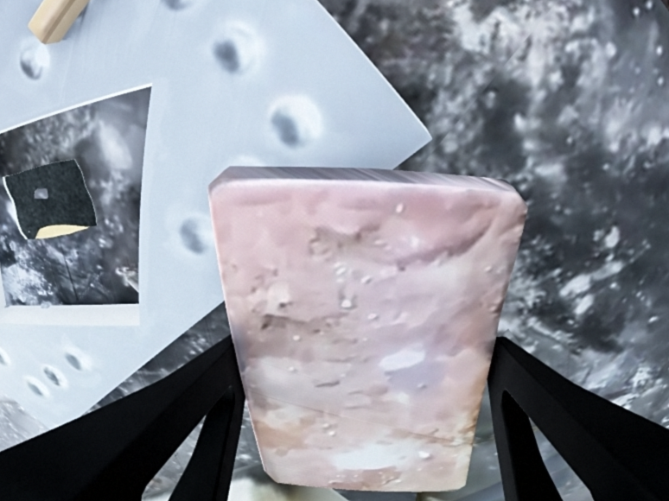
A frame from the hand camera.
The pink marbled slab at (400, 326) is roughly 64mm across.
